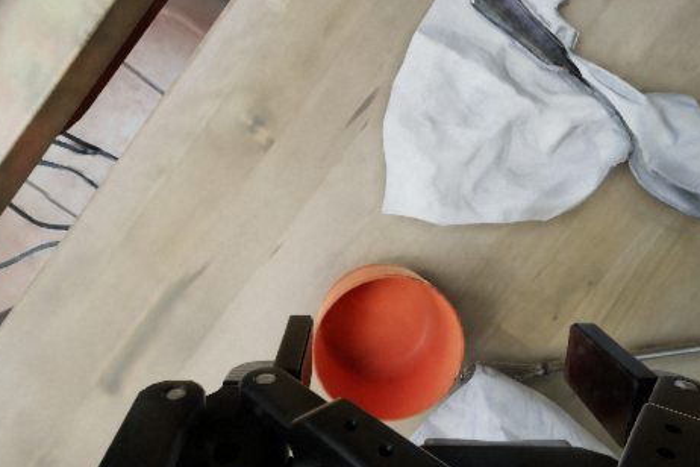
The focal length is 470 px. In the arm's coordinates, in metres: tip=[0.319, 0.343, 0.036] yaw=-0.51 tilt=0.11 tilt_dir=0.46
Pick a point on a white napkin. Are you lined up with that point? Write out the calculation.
White napkin: at (476, 120)
Spot straight below the gripper: (394, 271)
Offset right in the image: about 0.042 m
Offset up in the image: about 0.083 m
Image right, in the arm's axes = (cos(yaw), sin(yaw)) = (cos(-0.51), sin(-0.51)) = (0.873, -0.488)
Image up, in the arm's axes = (-sin(yaw), cos(yaw)) = (0.488, 0.873)
Move = offset right * image right + offset up * image up = 0.042 * (0.873, -0.488) + 0.083 * (0.488, 0.873) = (0.077, 0.052) m
Goal = tip + move = (0.319, 0.343) + (0.077, 0.052) = (0.396, 0.395) m
Length of the move = sqrt(0.077^2 + 0.052^2) = 0.093 m
Lined up (within 0.02 m)? 0.093 >= 0.02, so no
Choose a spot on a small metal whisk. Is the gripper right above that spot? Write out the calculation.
Small metal whisk: at (691, 347)
Spot straight below the gripper: (394, 271)
Offset right in the image: about 0.186 m
Offset up in the image: about -0.045 m
Image right, in the arm's axes = (cos(yaw), sin(yaw)) = (cos(-0.51), sin(-0.51)) = (0.873, -0.488)
Image up, in the arm's axes = (-sin(yaw), cos(yaw)) = (0.488, 0.873)
Move = offset right * image right + offset up * image up = 0.186 * (0.873, -0.488) + (-0.045) * (0.488, 0.873) = (0.140, -0.130) m
Goal = tip + move = (0.319, 0.343) + (0.140, -0.130) = (0.459, 0.213) m
Length of the move = sqrt(0.140^2 + (-0.130)^2) = 0.191 m
Lined up (within 0.02 m)? 0.191 >= 0.02, so no
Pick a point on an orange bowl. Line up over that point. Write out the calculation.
Orange bowl: at (388, 367)
Spot straight below the gripper: (394, 271)
Offset right in the image: about 0.000 m
Offset up in the image: about -0.057 m
Image right, in the arm's axes = (cos(yaw), sin(yaw)) = (cos(-0.51), sin(-0.51)) = (0.873, -0.488)
Image up, in the arm's axes = (-sin(yaw), cos(yaw)) = (0.488, 0.873)
Move = offset right * image right + offset up * image up = 0.000 * (0.873, -0.488) + (-0.057) * (0.488, 0.873) = (-0.028, -0.050) m
Goal = tip + move = (0.319, 0.343) + (-0.028, -0.050) = (0.291, 0.293) m
Length of the move = sqrt((-0.028)^2 + (-0.050)^2) = 0.057 m
Lined up to begin with (within 0.02 m)? 0.057 >= 0.02, so no
